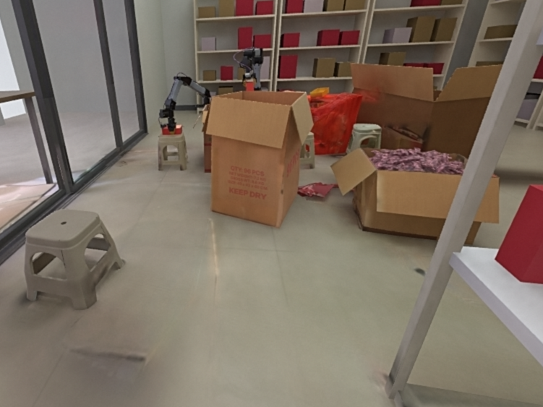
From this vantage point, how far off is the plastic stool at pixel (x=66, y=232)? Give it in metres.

Around 0.94 metres.

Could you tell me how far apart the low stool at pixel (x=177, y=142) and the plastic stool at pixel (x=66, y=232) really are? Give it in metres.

Around 1.46 metres.

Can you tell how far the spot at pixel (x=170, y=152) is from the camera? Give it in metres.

Around 2.51 metres.

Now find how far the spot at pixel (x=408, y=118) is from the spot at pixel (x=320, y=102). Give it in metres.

Around 0.76 metres.

